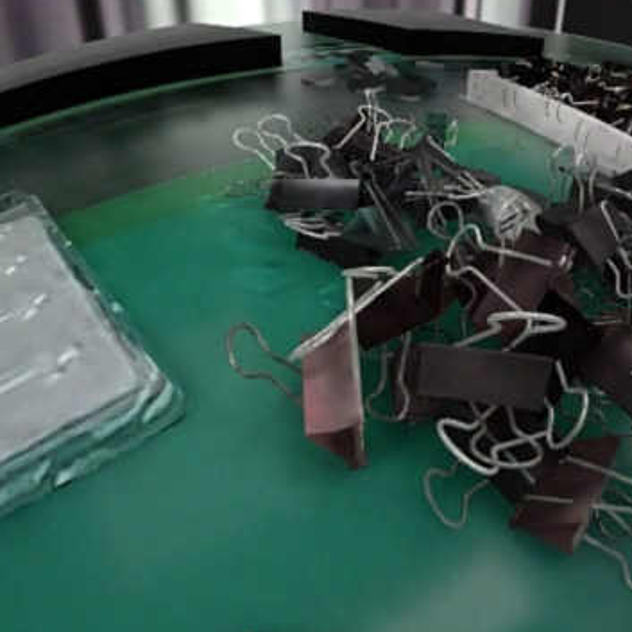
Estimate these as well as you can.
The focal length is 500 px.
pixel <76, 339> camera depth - 0.19 m
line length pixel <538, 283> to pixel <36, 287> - 0.21 m
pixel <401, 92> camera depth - 0.50 m
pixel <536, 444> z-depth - 0.13 m
